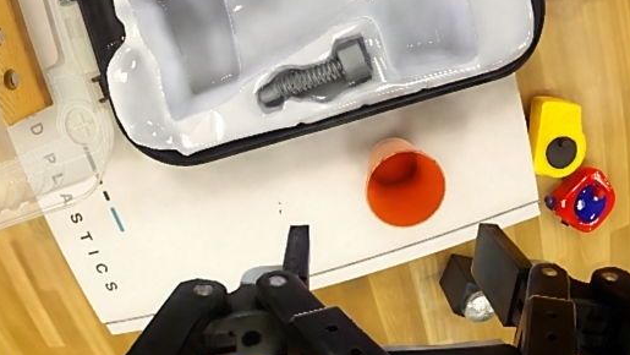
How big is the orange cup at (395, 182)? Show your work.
Physical span ≈ 4.1 cm
Edge pixels: (368, 169), (441, 205)
Span in pixels = √((441 - 368)² + (205 - 169)²) = 81 px
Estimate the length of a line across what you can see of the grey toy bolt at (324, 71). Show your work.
Physical span ≈ 5.2 cm
Edge pixels: (259, 96), (364, 56)
Span in pixels = √((364 - 259)² + (96 - 56)²) = 112 px
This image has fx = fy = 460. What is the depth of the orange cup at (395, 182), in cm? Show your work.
Depth = focal length × physical span / span in pixels = 460 × 4.1 / 81 = 23.3 cm
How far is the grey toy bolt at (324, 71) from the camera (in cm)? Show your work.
Depth = focal length × physical span / span in pixels = 460 × 5.2 / 112 = 21.4 cm
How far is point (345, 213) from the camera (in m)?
0.28
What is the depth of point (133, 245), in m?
0.29
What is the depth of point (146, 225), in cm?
29.1
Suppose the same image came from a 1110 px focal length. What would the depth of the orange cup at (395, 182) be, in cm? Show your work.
Depth = focal length × physical span / span in pixels = 1110 × 4.1 / 81 = 56.2 cm
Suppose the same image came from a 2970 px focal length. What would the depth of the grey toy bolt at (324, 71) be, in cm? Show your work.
Depth = focal length × physical span / span in pixels = 2970 × 5.2 / 112 = 137.9 cm
